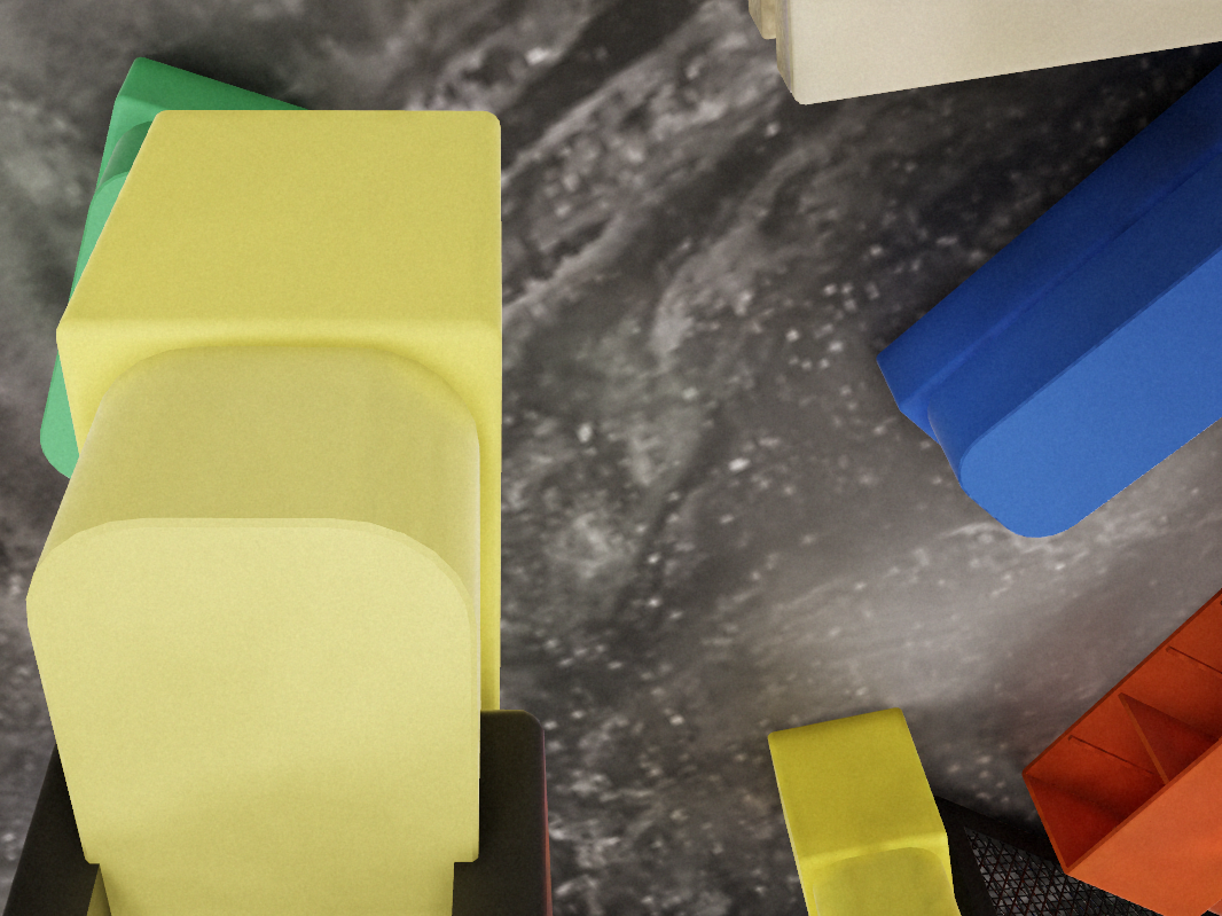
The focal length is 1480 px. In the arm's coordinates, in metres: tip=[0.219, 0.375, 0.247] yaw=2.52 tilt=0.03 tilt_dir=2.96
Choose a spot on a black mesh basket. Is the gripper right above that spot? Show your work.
Black mesh basket: pixel (958, 839)
Spot straight below the gripper: (373, 99)
Error right in the image ≈ 0.131 m
Error up in the image ≈ -0.177 m
Image right, in the arm's axes = (cos(yaw), sin(yaw)) = (cos(2.52), sin(2.52)) = (-0.813, 0.582)
Image up, in the arm's axes = (-sin(yaw), cos(yaw)) = (-0.582, -0.813)
Move = error right · image right + error up · image up = 0.131 · (-0.813, 0.582) + (-0.177) · (-0.582, -0.813) = (-0.003, 0.220) m
Goal = tip + move = (0.219, 0.375) + (-0.003, 0.220) = (0.216, 0.595) m
Length of the move = √((-0.003)² + 0.220²) = 0.220 m
Lined up (within 0.02 m)? 0.220 ≥ 0.02, so no
